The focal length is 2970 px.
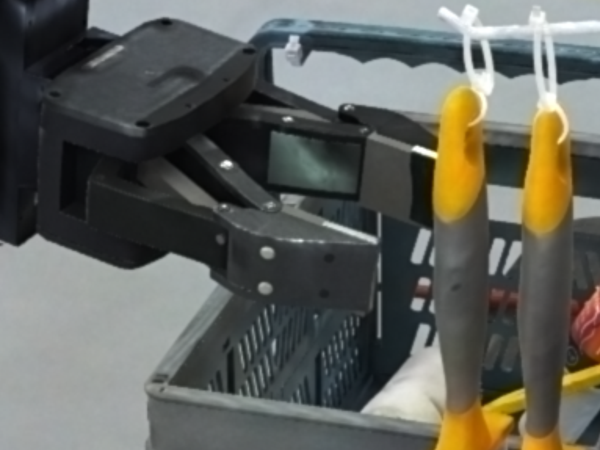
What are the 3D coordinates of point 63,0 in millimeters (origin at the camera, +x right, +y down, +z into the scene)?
(-82, -77, 1028)

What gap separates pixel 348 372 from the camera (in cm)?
148.9

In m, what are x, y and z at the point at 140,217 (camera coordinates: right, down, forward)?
(-0.053, -0.003, 0.980)

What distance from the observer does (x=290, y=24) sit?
1.288m

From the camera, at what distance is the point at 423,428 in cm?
118.2

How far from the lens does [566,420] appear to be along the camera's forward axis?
1.422 metres

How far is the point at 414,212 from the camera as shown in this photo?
1.021m

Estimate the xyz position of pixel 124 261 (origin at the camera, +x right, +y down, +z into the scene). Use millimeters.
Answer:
(-59, 12, 1004)

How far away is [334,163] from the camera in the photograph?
1024 mm

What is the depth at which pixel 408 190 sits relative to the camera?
1.018m

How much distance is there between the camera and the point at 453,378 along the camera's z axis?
1.002 m

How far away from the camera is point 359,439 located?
3.905ft
